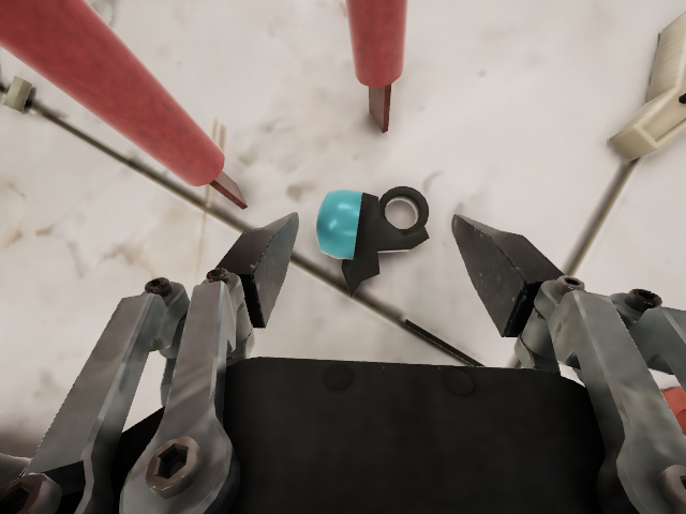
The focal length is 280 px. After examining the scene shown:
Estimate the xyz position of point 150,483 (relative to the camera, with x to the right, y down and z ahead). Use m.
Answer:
(-0.019, 0.022, 0.028)

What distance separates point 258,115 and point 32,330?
0.17m

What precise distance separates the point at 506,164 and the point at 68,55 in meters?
0.17

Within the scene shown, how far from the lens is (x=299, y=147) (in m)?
0.15

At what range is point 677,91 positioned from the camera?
0.433 ft

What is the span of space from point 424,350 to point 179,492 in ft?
0.43

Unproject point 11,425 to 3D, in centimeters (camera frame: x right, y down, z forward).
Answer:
(-17.7, 9.0, 15.1)

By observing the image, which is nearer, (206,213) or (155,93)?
(155,93)

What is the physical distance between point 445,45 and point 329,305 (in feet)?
0.50

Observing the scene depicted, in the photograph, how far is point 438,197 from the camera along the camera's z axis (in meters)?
0.15

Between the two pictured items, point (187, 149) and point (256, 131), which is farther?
point (256, 131)

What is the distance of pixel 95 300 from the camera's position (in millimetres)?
153

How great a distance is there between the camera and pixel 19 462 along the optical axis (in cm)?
12.7

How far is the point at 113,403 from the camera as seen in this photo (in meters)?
0.04

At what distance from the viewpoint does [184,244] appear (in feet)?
0.50

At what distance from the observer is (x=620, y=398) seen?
0.04 metres
